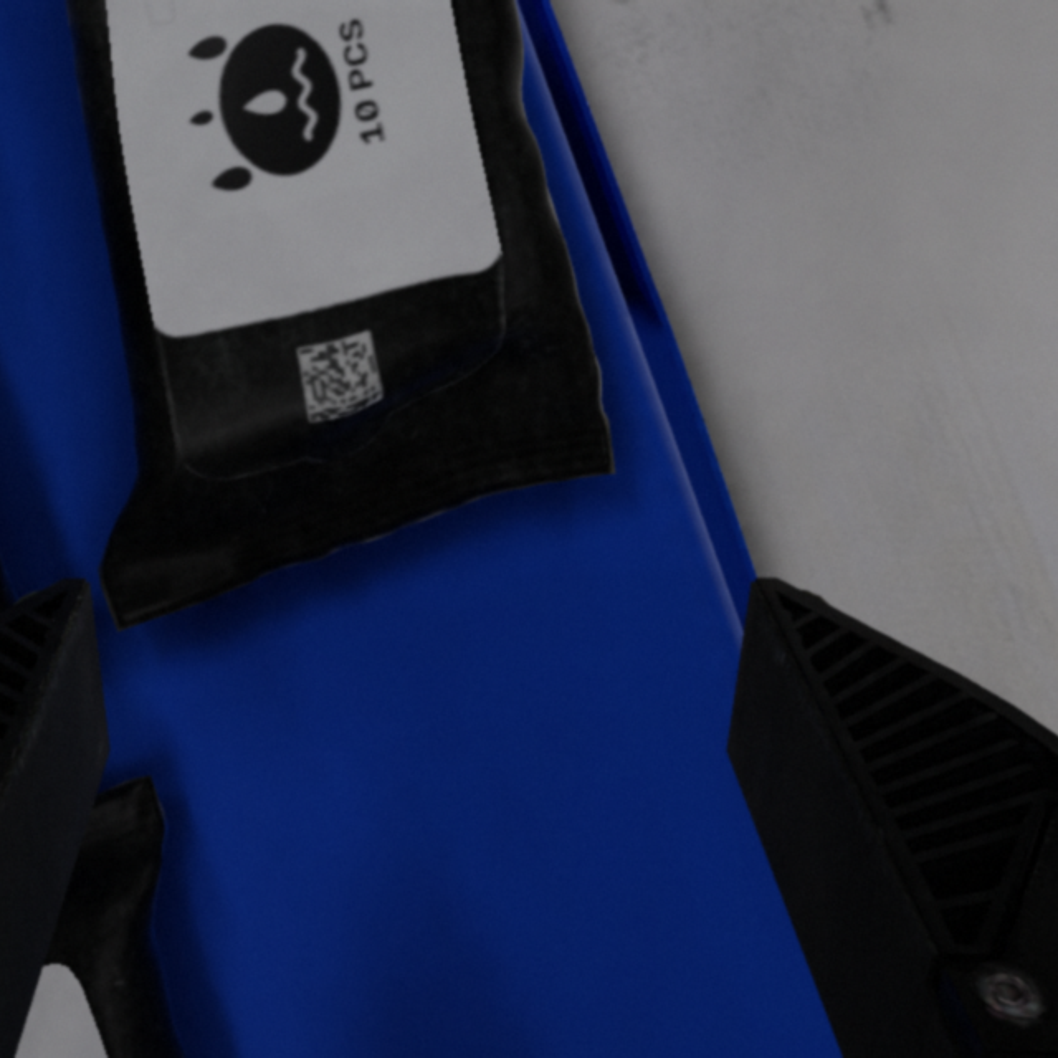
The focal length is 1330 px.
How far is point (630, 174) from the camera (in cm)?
31.7
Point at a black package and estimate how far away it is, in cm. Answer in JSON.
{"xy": [386, 167], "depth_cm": 20.0}
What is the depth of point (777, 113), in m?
0.319
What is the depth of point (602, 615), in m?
0.232
